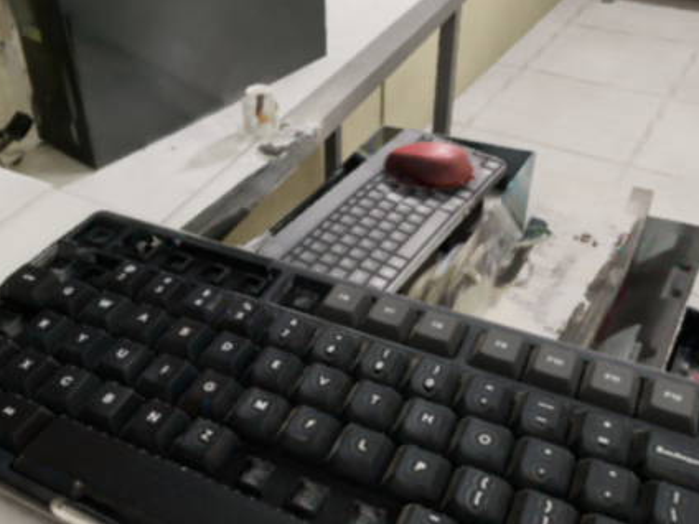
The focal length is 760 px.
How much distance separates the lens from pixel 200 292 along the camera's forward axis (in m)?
0.31

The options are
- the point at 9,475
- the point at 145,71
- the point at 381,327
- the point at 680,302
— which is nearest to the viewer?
the point at 9,475

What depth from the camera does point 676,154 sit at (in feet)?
5.97

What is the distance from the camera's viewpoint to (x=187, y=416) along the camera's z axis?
26.0 cm

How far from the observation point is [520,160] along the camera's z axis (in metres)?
0.90

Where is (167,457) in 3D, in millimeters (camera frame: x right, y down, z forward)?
(-60, 64, 247)

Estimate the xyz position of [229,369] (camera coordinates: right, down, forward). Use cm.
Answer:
(-4.4, 3.9, 27.6)

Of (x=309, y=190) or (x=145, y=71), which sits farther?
(x=309, y=190)

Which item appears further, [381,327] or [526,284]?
[526,284]

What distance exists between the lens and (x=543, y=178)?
1.06m

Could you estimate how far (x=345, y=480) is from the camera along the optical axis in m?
0.25

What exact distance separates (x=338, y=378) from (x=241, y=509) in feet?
0.20

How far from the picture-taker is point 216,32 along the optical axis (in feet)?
2.63

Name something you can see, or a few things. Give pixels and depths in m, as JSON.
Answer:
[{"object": "red mouse", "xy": [447, 160], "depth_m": 0.807}]

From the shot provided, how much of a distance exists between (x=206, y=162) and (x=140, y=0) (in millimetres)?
167

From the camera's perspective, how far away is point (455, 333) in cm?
29.0

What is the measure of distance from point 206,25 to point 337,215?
24.6 cm

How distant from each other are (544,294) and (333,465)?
2.169 ft
